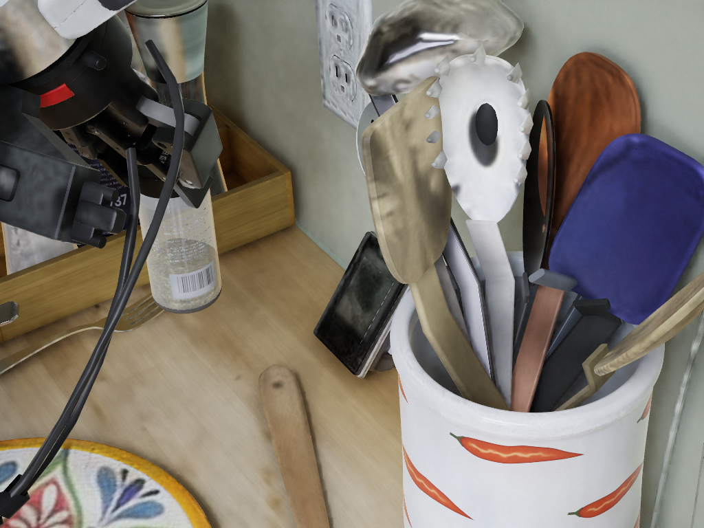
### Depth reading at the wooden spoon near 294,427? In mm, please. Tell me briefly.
874 mm from the camera.

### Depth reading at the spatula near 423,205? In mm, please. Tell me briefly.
672 mm from the camera.

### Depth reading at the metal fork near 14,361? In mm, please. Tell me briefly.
945 mm from the camera.

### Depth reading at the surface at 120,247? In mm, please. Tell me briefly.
994 mm from the camera.

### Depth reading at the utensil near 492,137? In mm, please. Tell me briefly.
673 mm from the camera.

